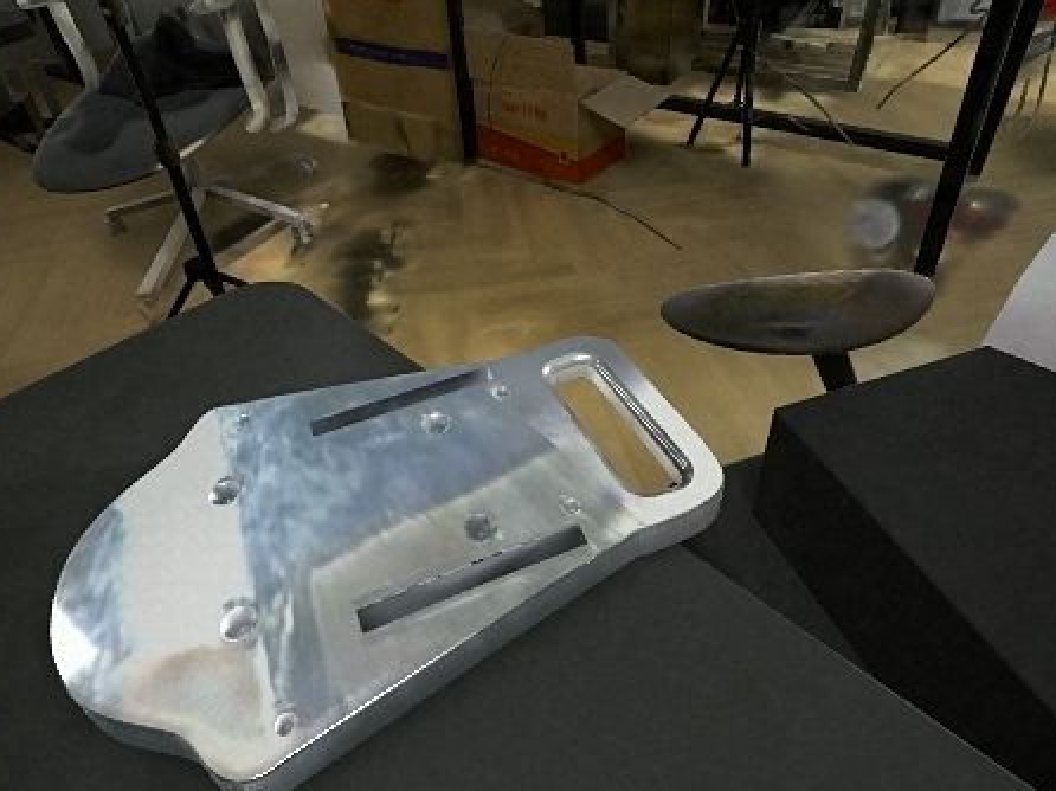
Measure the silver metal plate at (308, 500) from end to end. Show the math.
Physical span ≈ 27.6 cm
Endpoints: (82, 708), (629, 360)
Span in the image = √((629 − 82)² + (708 − 360)²) = 648 px
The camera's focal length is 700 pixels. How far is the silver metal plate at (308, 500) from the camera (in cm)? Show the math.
Distance from the camera = focal length × physical span / span in the image = 700 × 27.6 / 648 = 29.8 cm
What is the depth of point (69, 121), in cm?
170.9
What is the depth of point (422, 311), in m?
1.72
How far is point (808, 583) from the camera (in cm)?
56.1
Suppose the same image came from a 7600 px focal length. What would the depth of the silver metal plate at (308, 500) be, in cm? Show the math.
Distance from the camera = focal length × physical span / span in the image = 7600 × 27.6 / 648 = 323.7 cm
